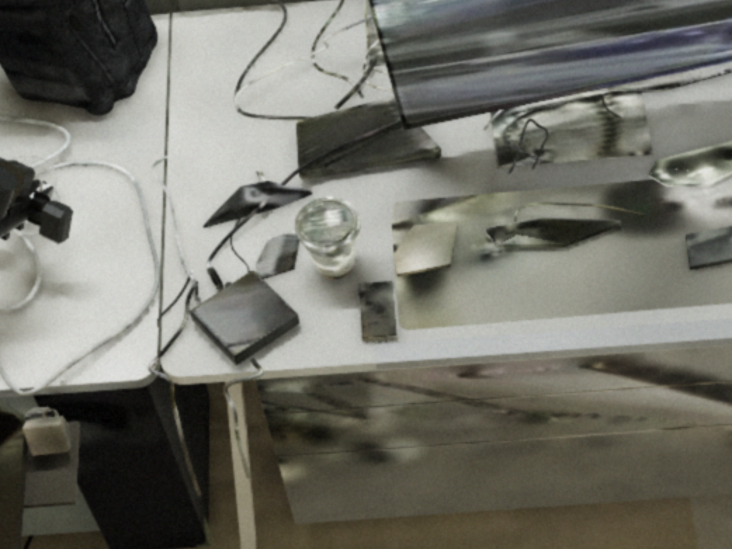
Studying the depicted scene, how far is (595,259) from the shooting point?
9.306 ft

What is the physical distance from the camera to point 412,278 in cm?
284.6

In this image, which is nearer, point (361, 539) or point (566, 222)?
point (566, 222)

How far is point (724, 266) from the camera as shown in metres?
2.809

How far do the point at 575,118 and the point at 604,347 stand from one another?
0.445 m

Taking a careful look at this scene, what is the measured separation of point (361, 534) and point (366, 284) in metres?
0.742

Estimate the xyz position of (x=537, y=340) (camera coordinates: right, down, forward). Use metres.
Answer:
(0.267, 0.103, 2.765)

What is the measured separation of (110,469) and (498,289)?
0.792 m

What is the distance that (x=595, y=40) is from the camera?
279.9cm

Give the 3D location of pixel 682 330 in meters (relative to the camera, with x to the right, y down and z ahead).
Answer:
(0.489, 0.087, 2.753)

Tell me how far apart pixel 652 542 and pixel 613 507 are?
3.98 inches

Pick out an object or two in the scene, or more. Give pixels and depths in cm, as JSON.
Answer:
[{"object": "dark grey slab", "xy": [729, 242], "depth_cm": 282.1}, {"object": "computer monitor", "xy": [503, 25], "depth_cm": 272.7}]

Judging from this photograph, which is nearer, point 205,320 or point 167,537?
point 205,320

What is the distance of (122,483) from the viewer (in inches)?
124.89

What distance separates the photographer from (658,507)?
3.377m

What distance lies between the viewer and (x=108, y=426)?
2991mm

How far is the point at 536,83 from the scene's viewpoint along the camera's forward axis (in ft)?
9.395

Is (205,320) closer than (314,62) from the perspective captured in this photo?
Yes
